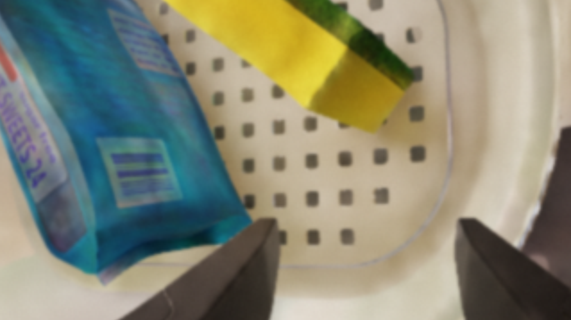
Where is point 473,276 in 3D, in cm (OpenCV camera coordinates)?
(3.8, 2.3, 9.0)

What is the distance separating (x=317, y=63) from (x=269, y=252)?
61mm

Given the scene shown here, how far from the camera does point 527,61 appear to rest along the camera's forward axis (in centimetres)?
14.4

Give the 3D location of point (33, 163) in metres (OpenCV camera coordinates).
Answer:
(-0.083, 0.002, 0.180)

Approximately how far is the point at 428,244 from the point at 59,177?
0.13m

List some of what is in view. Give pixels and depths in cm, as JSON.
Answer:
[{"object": "yellow sponge", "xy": [242, 6], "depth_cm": 14.9}, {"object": "blue package", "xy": [67, 138], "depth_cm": 17.3}]

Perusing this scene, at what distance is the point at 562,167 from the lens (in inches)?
6.66

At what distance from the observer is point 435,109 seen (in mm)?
188

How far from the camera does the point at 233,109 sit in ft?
0.77

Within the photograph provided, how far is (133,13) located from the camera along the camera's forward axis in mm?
247

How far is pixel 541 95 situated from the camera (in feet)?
0.45

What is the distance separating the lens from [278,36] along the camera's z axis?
0.15 m

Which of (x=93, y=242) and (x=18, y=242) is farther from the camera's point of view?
(x=18, y=242)

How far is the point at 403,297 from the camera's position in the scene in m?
0.18

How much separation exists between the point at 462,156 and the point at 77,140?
138 mm

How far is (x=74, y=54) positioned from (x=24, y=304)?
5.32 inches

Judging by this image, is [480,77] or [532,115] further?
[480,77]
